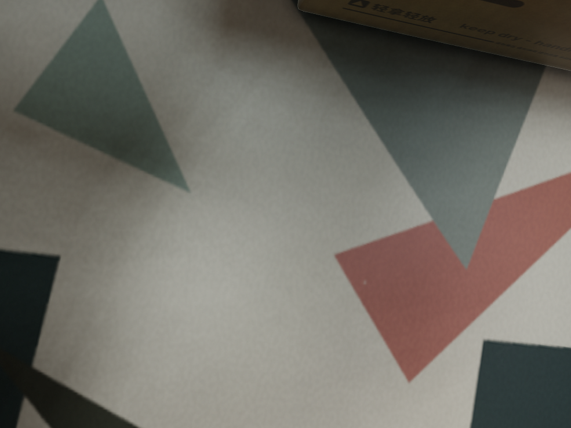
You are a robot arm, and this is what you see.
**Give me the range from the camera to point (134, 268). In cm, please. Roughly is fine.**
~22 cm

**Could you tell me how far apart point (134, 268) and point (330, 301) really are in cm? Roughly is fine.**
~7 cm

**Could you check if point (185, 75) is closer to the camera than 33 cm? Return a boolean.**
true

